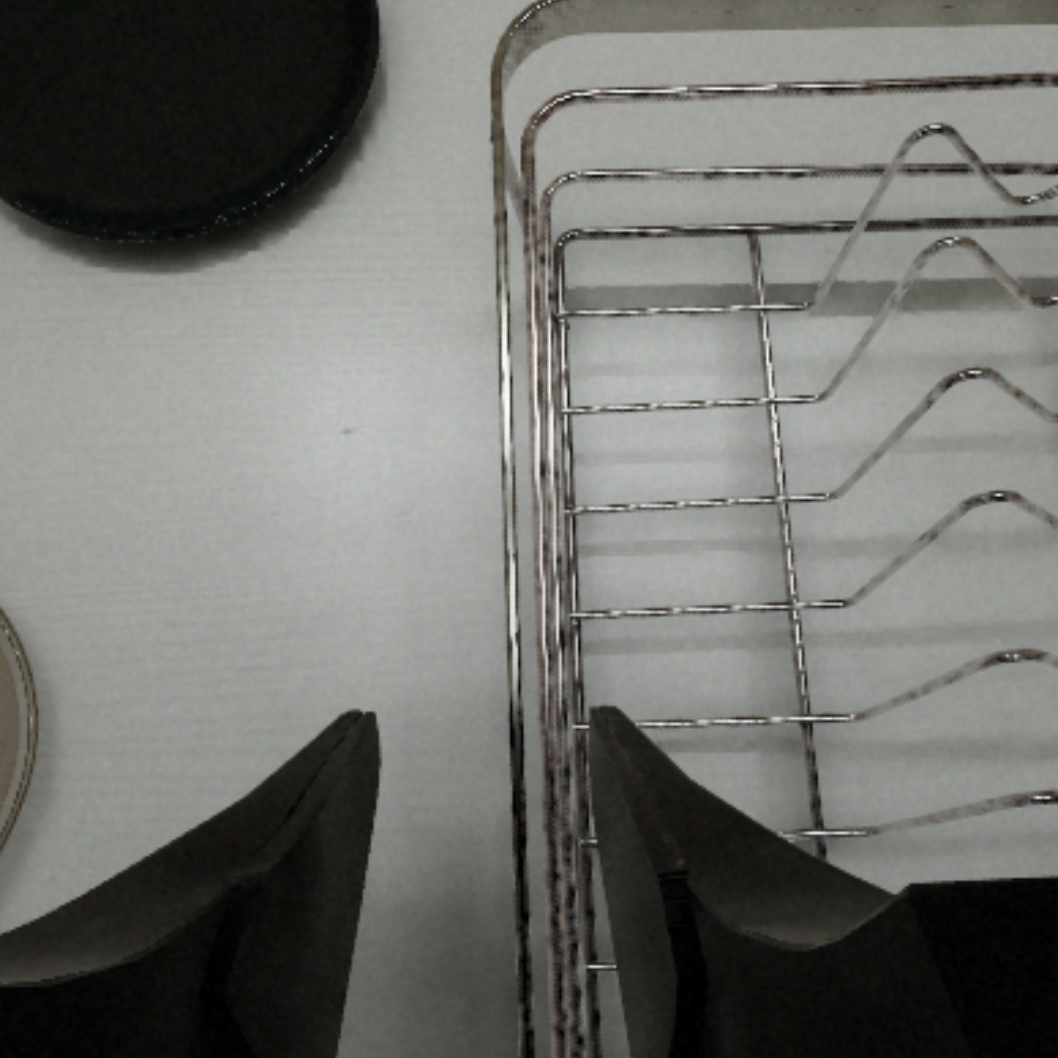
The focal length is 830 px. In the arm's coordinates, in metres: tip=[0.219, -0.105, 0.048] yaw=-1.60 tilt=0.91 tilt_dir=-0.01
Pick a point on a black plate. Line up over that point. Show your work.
Black plate: pixel (126, 25)
Spot straight below the gripper: (495, 672)
Gap right in the image ≈ -0.131 m
Gap up in the image ≈ 0.232 m
Image right, in the arm's axes = (cos(yaw), sin(yaw)) = (cos(-1.60), sin(-1.60)) = (-0.029, -1.000)
Image up, in the arm's axes = (-sin(yaw), cos(yaw)) = (1.000, -0.029)
Move = gap right × image right + gap up × image up = -0.131 × (-0.029, -1.000) + 0.232 × (1.000, -0.029) = (0.236, 0.124) m
Goal = tip + move = (0.219, -0.105) + (0.236, 0.124) = (0.455, 0.019) m
Distance to move = √(0.236² + 0.124²) = 0.267 m
Already lined up (within 0.02 m)? 0.267 ≥ 0.02, so no
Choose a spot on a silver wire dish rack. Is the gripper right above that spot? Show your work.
Silver wire dish rack: pixel (587, 9)
Spot straight below the gripper: (495, 672)
Gap right in the image ≈ 0.026 m
Gap up in the image ≈ 0.145 m
Image right, in the arm's axes = (cos(yaw), sin(yaw)) = (cos(-1.60), sin(-1.60)) = (-0.029, -1.000)
Image up, in the arm's axes = (-sin(yaw), cos(yaw)) = (1.000, -0.029)
Move = gap right × image right + gap up × image up = 0.026 × (-0.029, -1.000) + 0.145 × (1.000, -0.029) = (0.144, -0.030) m
Goal = tip + move = (0.219, -0.105) + (0.144, -0.030) = (0.363, -0.135) m
Distance to move = √(0.144² + (-0.030)²) = 0.147 m
Lined up (within 0.02 m)? 0.147 ≥ 0.02, so no
